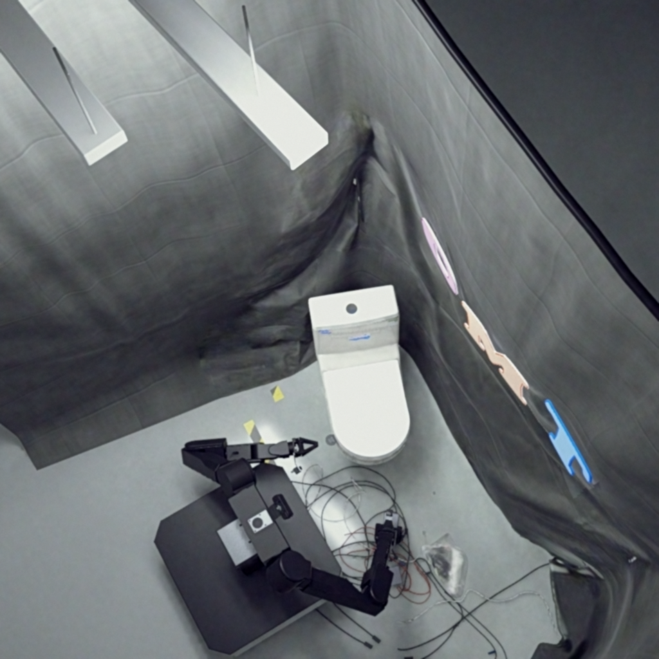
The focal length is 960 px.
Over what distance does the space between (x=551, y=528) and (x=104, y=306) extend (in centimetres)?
189.3

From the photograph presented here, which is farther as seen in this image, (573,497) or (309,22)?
(573,497)

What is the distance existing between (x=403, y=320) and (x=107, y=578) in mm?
1698

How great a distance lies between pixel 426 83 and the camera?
258.3 centimetres

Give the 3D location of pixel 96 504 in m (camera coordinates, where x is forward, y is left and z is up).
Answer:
(4.252, 1.026, -0.770)

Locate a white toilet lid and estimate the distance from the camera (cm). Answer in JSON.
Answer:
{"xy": [361, 422], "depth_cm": 387.8}

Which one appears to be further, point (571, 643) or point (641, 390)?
point (571, 643)

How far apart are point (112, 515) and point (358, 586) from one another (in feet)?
3.669

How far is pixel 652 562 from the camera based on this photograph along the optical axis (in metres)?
3.059

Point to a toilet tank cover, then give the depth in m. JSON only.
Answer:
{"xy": [374, 300], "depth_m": 3.787}

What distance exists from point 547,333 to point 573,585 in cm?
185.3

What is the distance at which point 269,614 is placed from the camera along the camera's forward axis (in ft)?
12.535

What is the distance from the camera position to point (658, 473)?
8.100 ft

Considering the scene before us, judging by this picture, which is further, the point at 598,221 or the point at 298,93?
the point at 598,221

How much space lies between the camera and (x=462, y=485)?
13.861 ft

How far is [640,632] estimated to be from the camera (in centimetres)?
290.9

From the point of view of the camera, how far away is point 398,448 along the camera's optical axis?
12.661 feet

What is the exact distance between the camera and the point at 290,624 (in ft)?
13.277

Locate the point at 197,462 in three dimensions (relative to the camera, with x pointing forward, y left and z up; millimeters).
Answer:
(3765, 514, -519)

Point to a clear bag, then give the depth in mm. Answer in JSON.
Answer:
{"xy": [444, 562], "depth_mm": 4089}
